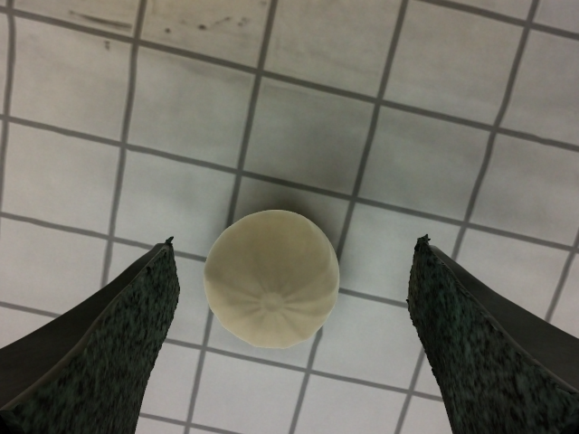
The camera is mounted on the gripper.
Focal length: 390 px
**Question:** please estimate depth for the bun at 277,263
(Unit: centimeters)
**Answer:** 12.5 cm

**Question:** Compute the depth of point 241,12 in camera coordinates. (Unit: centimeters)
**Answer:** 14.5 cm

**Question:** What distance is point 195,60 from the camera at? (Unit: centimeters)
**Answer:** 14.6 cm

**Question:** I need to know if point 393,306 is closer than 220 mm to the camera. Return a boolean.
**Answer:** true

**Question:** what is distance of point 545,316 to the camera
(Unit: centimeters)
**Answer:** 16.7 cm

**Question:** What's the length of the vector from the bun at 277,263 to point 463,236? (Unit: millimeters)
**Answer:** 85 mm

